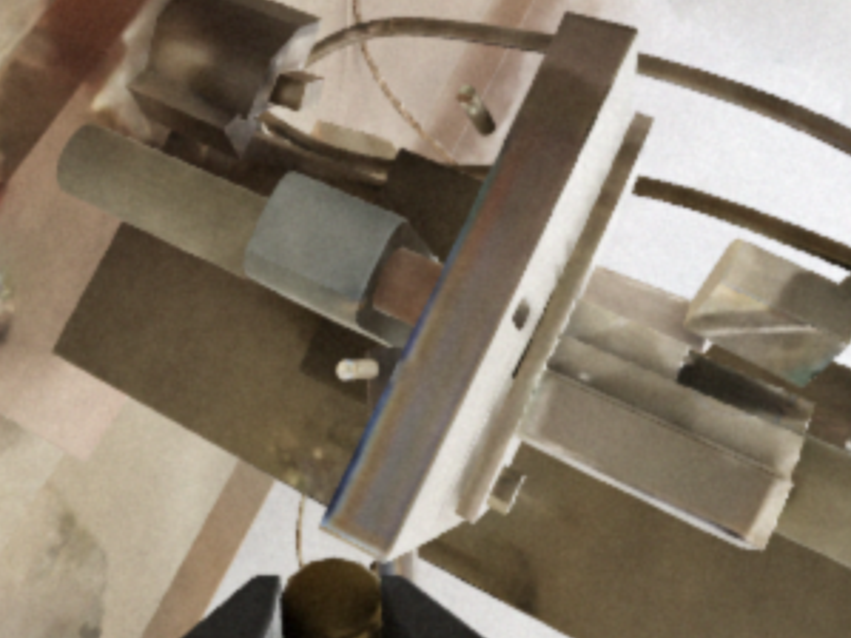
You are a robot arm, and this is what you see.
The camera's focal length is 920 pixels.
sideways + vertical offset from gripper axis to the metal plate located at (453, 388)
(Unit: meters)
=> right by 0.037 and down by 0.032
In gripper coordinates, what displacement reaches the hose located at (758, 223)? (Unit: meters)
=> right by 0.209, down by 0.023 and forward by 0.345
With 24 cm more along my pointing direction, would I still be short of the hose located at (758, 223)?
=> yes
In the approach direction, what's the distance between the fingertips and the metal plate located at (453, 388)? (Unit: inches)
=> 6.0
